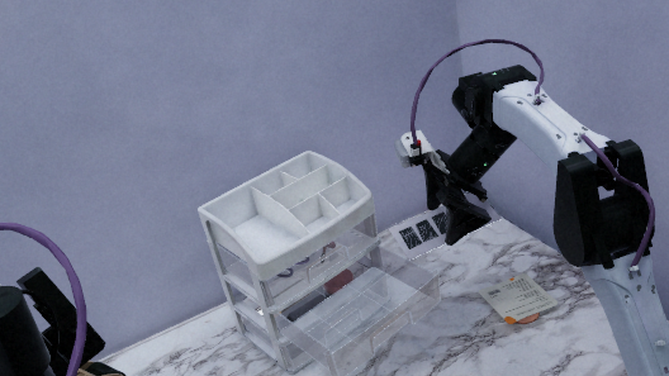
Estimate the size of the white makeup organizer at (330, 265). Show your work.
Actual size ~ 32.3 cm
Edge pixels: (235, 322), (374, 211)
Size in the image = sqrt((374 - 235)**2 + (322 - 211)**2) = 178 px
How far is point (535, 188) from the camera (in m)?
1.302
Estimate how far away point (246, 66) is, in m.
1.117
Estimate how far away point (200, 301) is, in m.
1.239
